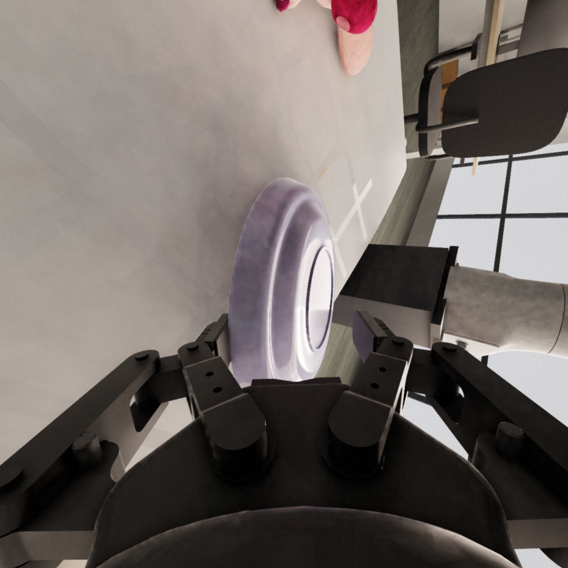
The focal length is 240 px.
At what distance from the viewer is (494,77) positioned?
122.2cm

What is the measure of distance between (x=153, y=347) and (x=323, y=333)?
13.9cm

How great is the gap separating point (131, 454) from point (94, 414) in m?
0.023

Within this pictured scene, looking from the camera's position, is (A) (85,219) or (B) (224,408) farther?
(A) (85,219)

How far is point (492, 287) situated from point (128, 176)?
0.475 m

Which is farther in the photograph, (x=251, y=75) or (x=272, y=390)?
(x=251, y=75)

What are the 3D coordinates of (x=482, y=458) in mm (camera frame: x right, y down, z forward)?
(52, 46, 61)

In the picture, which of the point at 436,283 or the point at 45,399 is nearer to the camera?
the point at 45,399

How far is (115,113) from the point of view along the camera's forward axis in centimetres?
12.4

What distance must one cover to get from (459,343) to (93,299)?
498 mm

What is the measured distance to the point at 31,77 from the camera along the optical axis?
10.2 centimetres

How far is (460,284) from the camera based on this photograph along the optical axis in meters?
0.383

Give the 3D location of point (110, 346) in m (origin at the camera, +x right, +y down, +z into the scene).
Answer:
(-0.095, 0.035, 0.137)

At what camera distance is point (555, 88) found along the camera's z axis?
1.117 m

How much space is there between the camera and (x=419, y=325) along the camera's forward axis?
41.9 centimetres

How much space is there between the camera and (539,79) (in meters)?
1.130

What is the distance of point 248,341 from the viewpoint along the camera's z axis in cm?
12.8
